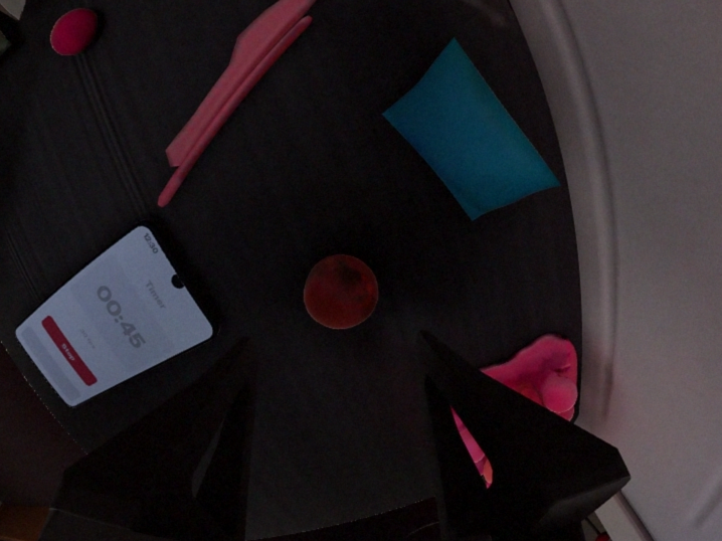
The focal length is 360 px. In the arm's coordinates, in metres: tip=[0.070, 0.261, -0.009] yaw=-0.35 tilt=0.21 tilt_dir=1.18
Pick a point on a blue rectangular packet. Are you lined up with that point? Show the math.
Blue rectangular packet: at (454, 145)
Where the gripper would land: (333, 308)
Error right in the picture: about 0.046 m
Error up in the picture: about 0.066 m
Picture right, in the arm's axes = (cos(yaw), sin(yaw)) = (cos(-0.35), sin(-0.35)) = (0.939, -0.343)
Picture up, in the arm's axes = (-sin(yaw), cos(yaw)) = (0.343, 0.939)
Move = error right * picture right + error up * picture up = 0.046 * (0.939, -0.343) + 0.066 * (0.343, 0.939) = (0.066, 0.046) m
New position = tip + move = (0.070, 0.261) + (0.066, 0.046) = (0.136, 0.307) m
Length of the move = sqrt(0.066^2 + 0.046^2) = 0.080 m
Lined up (within 0.02 m)? 0.080 >= 0.02, so no
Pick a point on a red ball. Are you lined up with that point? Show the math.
Red ball: at (335, 283)
Where the gripper would land: (333, 308)
Error right in the picture: about 0.001 m
Error up in the picture: about 0.010 m
Picture right, in the arm's axes = (cos(yaw), sin(yaw)) = (cos(-0.35), sin(-0.35)) = (0.939, -0.343)
Picture up, in the arm's axes = (-sin(yaw), cos(yaw)) = (0.343, 0.939)
Move = error right * picture right + error up * picture up = 0.001 * (0.939, -0.343) + 0.010 * (0.343, 0.939) = (0.004, 0.009) m
New position = tip + move = (0.070, 0.261) + (0.004, 0.009) = (0.074, 0.270) m
Length of the move = sqrt(0.004^2 + 0.009^2) = 0.010 m
Lined up (within 0.02 m)? 0.010 < 0.02, so yes
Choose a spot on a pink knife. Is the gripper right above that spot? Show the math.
Pink knife: at (254, 45)
Where the gripper would land: (333, 308)
Error right in the picture: about -0.030 m
Error up in the picture: about 0.112 m
Picture right, in the arm's axes = (cos(yaw), sin(yaw)) = (cos(-0.35), sin(-0.35)) = (0.939, -0.343)
Picture up, in the arm's axes = (-sin(yaw), cos(yaw)) = (0.343, 0.939)
Move = error right * picture right + error up * picture up = -0.030 * (0.939, -0.343) + 0.112 * (0.343, 0.939) = (0.010, 0.115) m
New position = tip + move = (0.070, 0.261) + (0.010, 0.115) = (0.080, 0.376) m
Length of the move = sqrt(0.010^2 + 0.115^2) = 0.115 m
Lined up (within 0.02 m)? 0.115 >= 0.02, so no
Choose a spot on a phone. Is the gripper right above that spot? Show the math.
Phone: at (82, 318)
Where the gripper would land: (333, 308)
Error right in the picture: about -0.140 m
Error up in the picture: about -0.013 m
Picture right, in the arm's axes = (cos(yaw), sin(yaw)) = (cos(-0.35), sin(-0.35)) = (0.939, -0.343)
Picture up, in the arm's axes = (-sin(yaw), cos(yaw)) = (0.343, 0.939)
Move = error right * picture right + error up * picture up = -0.140 * (0.939, -0.343) + (-0.013) * (0.343, 0.939) = (-0.136, 0.036) m
New position = tip + move = (0.070, 0.261) + (-0.136, 0.036) = (-0.066, 0.297) m
Length of the move = sqrt((-0.136)^2 + 0.036^2) = 0.141 m
Lined up (within 0.02 m)? 0.141 >= 0.02, so no
